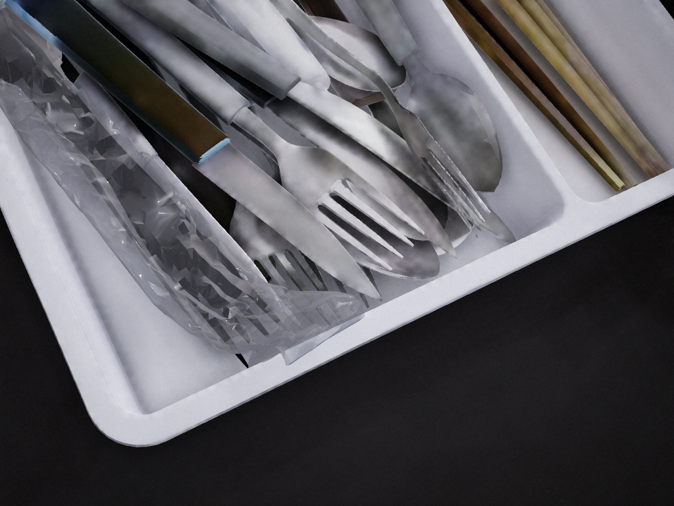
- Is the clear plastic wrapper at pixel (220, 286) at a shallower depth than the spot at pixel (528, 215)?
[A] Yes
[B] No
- [A]
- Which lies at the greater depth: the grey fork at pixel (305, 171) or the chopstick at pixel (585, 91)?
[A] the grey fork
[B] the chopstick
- [B]
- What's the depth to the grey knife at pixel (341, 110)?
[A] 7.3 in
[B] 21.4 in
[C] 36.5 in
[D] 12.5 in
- [D]
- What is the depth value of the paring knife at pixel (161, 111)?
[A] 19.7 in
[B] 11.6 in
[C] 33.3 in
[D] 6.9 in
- [B]
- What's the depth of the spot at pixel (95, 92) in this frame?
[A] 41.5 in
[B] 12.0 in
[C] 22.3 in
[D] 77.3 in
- [B]
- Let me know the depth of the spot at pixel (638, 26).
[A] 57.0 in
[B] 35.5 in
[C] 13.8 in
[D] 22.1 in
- [C]
